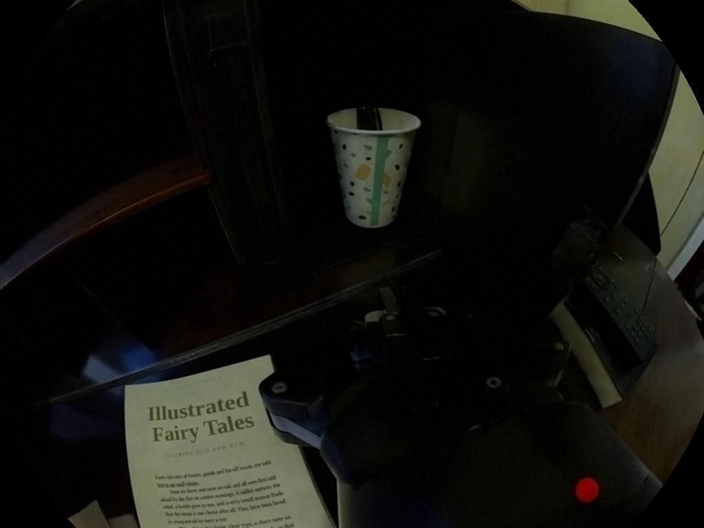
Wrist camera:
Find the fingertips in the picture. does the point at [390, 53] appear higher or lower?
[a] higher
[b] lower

[a]

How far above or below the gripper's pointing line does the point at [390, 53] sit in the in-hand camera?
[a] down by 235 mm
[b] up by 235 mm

[b]

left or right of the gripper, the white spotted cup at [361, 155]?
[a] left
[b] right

[a]

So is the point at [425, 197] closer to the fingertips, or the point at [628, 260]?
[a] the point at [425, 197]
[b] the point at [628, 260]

[a]

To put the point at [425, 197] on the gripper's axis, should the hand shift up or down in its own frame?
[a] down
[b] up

[b]

